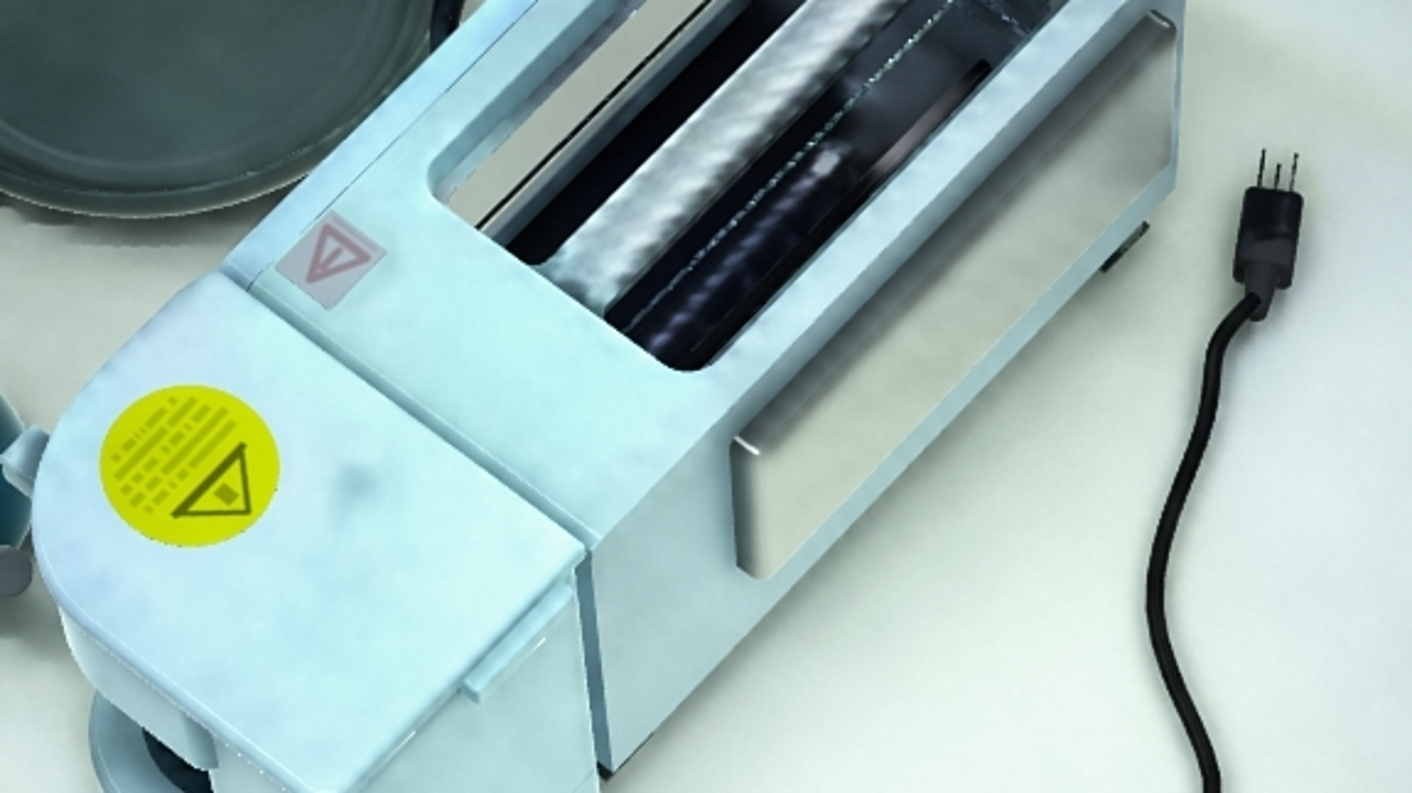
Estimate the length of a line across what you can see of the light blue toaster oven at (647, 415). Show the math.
Actual span: about 24.0 cm
Endpoints: (351, 133), (809, 569)
Apparent span = sqrt((809 - 351)^2 + (569 - 133)^2) = 632 px
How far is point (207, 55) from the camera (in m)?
2.49
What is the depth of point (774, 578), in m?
2.33
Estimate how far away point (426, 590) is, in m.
2.15
